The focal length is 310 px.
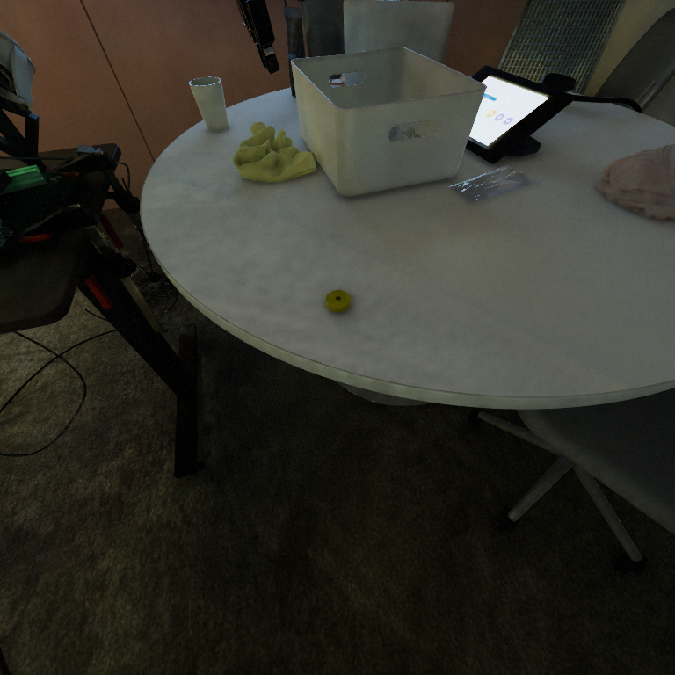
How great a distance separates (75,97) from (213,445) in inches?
74.36

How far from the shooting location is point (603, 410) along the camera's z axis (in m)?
0.630

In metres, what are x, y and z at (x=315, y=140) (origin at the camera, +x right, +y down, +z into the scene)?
(-0.048, -0.441, 0.697)

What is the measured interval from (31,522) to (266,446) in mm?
712

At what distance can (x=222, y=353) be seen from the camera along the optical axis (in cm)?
129.6

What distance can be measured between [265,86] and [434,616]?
2421 mm

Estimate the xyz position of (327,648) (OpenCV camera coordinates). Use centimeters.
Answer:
(-2.5, 75.4, 75.6)

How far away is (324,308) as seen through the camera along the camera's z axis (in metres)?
0.458

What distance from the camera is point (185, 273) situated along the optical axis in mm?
512

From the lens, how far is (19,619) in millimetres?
800

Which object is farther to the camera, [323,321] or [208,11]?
[208,11]

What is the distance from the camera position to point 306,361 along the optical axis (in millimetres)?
407

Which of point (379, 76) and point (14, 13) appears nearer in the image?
point (379, 76)

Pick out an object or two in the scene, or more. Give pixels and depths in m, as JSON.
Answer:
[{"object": "white plastic bin", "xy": [366, 150], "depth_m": 0.574}, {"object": "yellow cloth", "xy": [286, 163], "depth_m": 0.706}, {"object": "clear plastic sheet", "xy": [496, 179], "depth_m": 0.672}, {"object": "white mug", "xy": [207, 90], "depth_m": 0.803}]

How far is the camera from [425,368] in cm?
39.2

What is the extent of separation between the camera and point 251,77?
5.617 ft

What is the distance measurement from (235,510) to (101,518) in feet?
1.318

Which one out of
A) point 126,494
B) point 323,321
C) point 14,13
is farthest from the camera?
point 14,13
